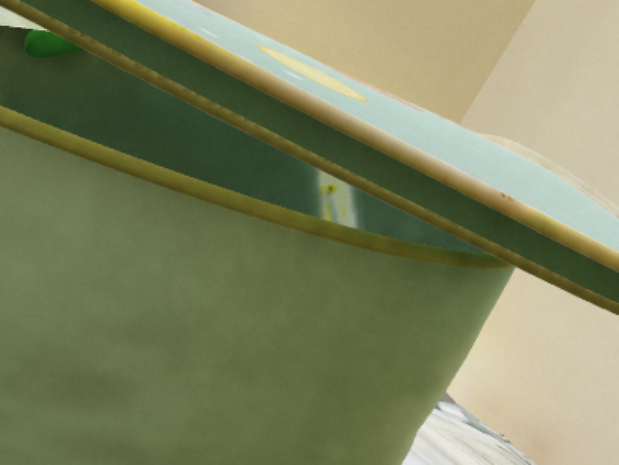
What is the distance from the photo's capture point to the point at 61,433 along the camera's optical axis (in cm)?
29.3

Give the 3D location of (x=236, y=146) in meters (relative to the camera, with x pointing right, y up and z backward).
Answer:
(-0.024, 0.028, -0.483)

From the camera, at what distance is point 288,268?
0.29 meters

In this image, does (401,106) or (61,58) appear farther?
(61,58)

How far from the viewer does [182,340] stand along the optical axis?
29.2 cm

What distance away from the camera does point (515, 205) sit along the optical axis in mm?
282

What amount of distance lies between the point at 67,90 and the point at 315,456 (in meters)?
0.20

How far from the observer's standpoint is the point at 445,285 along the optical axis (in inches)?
12.24

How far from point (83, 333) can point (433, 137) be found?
0.284ft

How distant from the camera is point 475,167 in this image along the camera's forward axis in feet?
1.00

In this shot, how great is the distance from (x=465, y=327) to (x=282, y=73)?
75mm

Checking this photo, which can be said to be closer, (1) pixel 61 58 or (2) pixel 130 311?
(2) pixel 130 311

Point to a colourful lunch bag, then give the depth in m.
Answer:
(242, 274), 0.291 m

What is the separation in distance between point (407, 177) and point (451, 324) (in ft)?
0.17

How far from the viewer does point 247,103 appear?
272mm

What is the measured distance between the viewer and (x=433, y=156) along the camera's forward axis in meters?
0.28

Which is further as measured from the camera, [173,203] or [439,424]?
[439,424]

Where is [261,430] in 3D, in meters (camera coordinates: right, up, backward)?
(-0.010, -0.041, -0.302)
